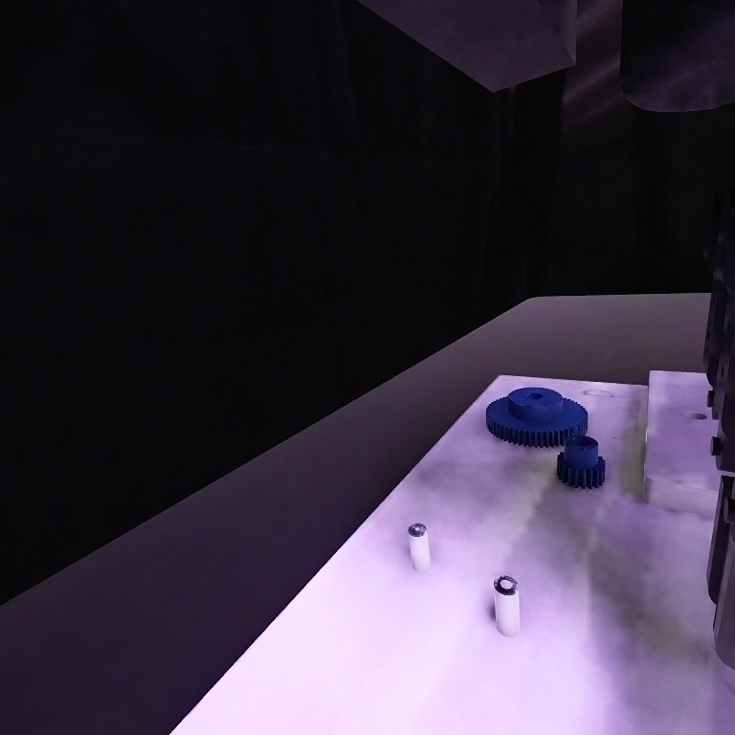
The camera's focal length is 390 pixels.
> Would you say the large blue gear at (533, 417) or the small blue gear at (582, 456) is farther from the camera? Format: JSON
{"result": "large blue gear"}
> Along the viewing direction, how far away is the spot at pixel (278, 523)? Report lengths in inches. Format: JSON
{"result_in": 8}
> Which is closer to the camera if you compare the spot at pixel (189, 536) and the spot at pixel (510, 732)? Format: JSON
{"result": "spot at pixel (510, 732)"}
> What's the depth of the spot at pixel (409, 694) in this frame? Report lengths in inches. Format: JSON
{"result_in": 5}
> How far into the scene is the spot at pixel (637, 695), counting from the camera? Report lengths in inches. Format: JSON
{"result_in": 4}
